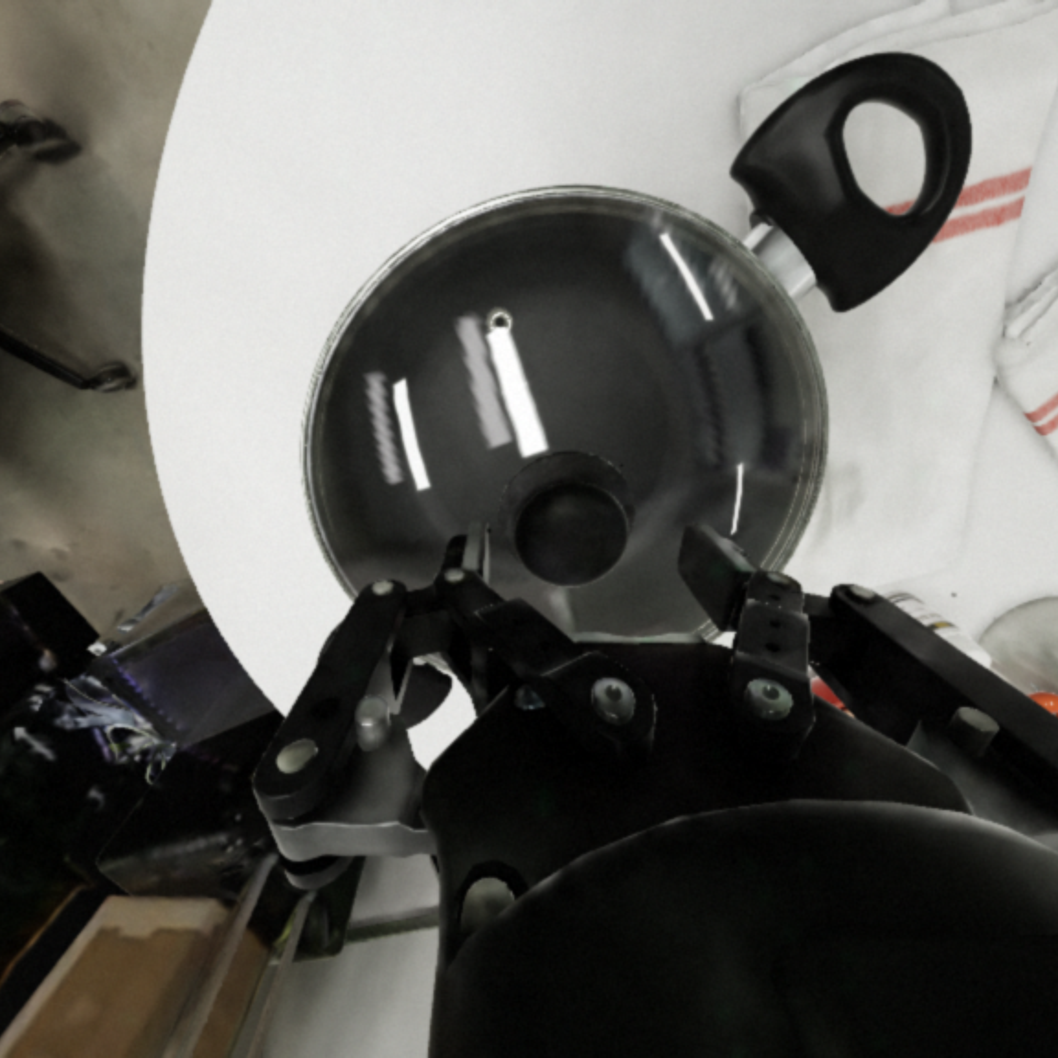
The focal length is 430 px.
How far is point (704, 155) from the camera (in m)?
0.240
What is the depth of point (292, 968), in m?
0.920
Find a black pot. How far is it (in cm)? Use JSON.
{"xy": [851, 258], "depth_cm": 16.8}
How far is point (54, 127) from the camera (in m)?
0.767
